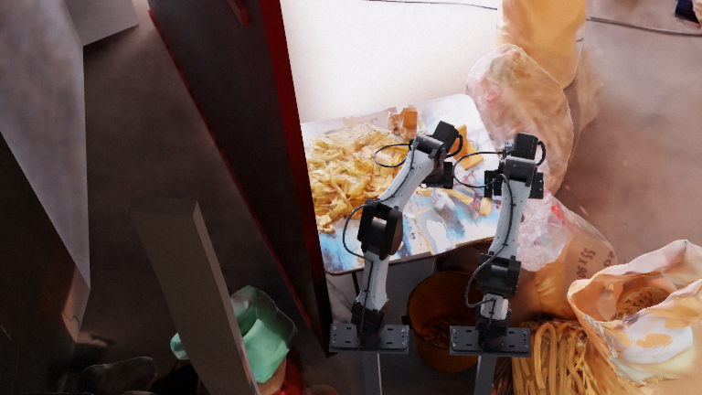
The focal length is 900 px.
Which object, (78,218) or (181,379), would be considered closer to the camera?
(181,379)

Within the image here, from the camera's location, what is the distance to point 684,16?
3671 millimetres

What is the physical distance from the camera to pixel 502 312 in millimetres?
2182

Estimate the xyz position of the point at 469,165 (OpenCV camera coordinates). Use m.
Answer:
(0.358, -0.098, 2.707)

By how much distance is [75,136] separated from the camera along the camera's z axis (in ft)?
10.96

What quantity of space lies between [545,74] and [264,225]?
112.2cm

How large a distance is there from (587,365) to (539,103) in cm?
94.7

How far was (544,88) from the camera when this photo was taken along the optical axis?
315.4 cm

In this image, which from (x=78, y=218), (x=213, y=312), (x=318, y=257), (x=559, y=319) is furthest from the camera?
(x=78, y=218)

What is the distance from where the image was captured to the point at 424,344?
271.0 centimetres

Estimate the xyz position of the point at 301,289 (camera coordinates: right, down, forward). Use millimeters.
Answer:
(-154, 284, 2766)

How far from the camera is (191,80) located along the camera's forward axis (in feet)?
11.04

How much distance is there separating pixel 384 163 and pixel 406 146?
0.10 metres

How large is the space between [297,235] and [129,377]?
2.411 ft

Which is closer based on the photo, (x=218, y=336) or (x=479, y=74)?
(x=218, y=336)

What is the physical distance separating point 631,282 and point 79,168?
6.470 feet

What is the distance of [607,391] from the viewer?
2641mm

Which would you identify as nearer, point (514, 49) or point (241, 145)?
point (241, 145)

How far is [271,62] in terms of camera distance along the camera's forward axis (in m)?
1.76

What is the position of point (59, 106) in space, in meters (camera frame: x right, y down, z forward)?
(-1.036, -0.324, 3.187)

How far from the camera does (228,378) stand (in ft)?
7.66

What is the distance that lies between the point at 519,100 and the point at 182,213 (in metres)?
1.65

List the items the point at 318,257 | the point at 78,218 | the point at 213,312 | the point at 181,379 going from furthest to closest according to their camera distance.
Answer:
the point at 78,218, the point at 181,379, the point at 318,257, the point at 213,312
